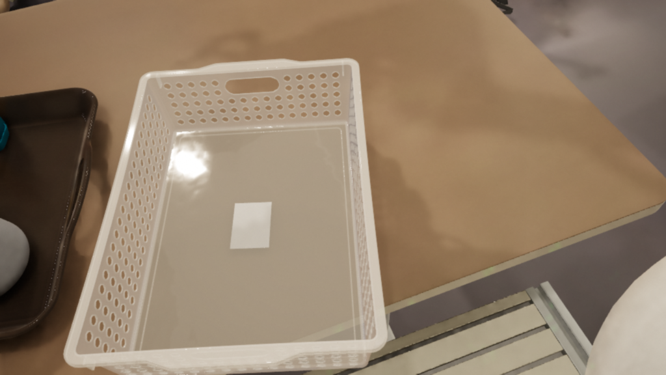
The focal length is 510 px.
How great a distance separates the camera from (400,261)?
1.471 ft

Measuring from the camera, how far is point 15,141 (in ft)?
1.82

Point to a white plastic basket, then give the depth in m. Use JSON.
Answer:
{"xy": [240, 262], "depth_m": 0.452}

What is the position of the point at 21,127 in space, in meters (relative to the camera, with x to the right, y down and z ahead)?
(-0.350, -0.067, 0.568)

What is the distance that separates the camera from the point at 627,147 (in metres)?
0.51

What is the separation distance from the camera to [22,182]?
52.0 centimetres

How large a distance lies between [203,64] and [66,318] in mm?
331

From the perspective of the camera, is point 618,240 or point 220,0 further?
point 618,240

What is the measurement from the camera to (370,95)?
57.6cm

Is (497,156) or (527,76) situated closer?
(497,156)

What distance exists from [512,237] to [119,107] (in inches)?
17.68

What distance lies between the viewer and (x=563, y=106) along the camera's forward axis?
21.67 inches

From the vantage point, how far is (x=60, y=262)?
43.1 cm

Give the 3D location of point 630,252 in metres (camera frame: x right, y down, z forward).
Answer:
(0.836, 0.182, 1.424)

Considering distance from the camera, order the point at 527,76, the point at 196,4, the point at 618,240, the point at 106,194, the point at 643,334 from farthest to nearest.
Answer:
the point at 618,240
the point at 196,4
the point at 527,76
the point at 106,194
the point at 643,334

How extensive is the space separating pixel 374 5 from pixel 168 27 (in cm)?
27.7

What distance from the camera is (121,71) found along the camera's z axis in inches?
24.55

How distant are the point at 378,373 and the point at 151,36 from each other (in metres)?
0.50
